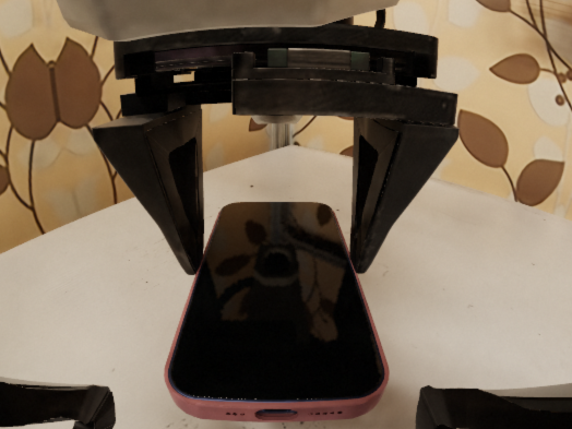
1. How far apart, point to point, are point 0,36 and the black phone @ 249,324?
0.480 meters.
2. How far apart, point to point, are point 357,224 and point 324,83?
0.077 meters.
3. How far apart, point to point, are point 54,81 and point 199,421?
0.458 meters.
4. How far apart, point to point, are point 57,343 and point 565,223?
0.623 meters.
